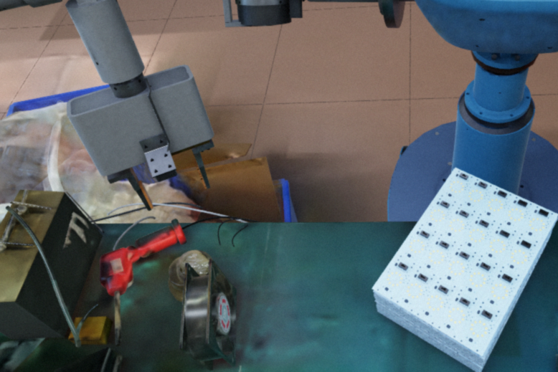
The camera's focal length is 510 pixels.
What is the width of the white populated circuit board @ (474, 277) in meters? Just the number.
0.167
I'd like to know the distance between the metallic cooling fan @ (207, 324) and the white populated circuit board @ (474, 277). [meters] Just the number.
0.363
